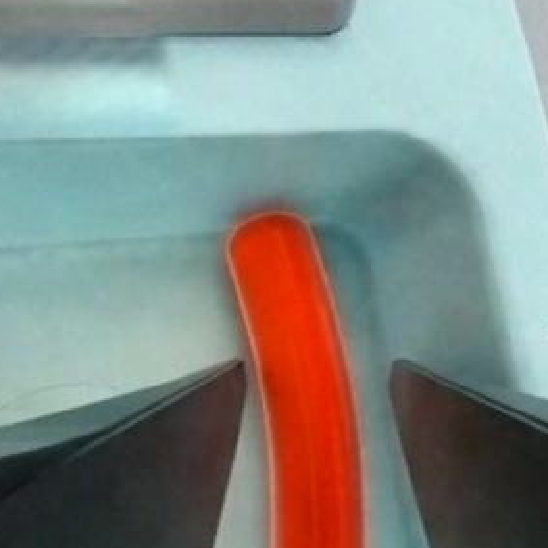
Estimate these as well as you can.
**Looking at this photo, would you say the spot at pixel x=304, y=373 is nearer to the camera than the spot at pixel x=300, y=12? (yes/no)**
No.

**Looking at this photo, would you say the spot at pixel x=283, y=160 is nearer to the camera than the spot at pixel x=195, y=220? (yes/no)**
Yes.

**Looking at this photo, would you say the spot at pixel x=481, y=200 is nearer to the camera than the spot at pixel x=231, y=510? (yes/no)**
Yes.

